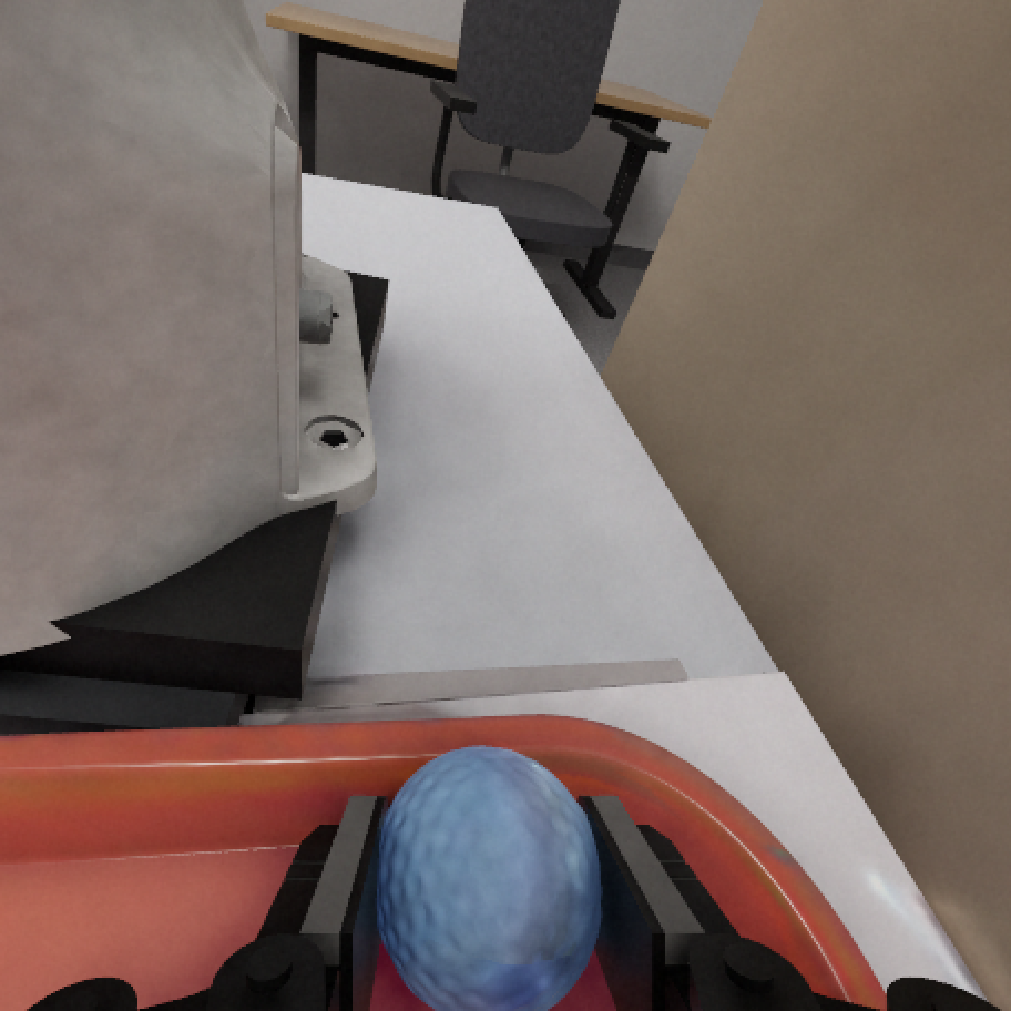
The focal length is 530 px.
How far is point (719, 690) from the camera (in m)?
0.166
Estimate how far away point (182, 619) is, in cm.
11.0
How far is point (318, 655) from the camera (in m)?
0.154
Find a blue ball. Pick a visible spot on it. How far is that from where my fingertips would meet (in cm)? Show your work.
Where the fingertips would meet: at (483, 862), depth ≈ 9.8 cm
Blue ball: at (524, 859), depth ≈ 8.0 cm
Ahead = object depth − fingertip depth = 8.0 − 9.8 = -1.8 cm
Right of the fingertips ≈ 0.5 cm
Down from the fingertips ≈ -1.2 cm
Total distance = √(ahead² + right² + down²) = √((-1.8)² + 0.5² + (-1.2)²) = 2.2 cm
